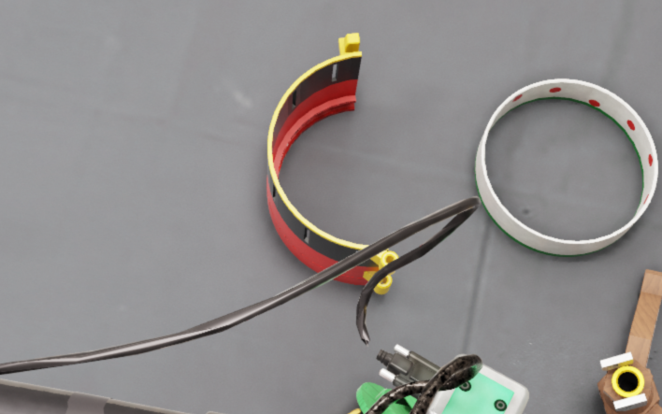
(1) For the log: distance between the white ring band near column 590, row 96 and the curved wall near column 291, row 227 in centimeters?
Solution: 25.6
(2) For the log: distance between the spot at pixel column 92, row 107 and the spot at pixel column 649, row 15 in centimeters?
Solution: 43.8
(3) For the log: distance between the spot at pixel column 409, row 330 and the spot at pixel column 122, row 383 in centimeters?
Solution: 20.5
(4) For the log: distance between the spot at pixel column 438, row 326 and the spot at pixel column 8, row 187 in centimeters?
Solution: 32.9
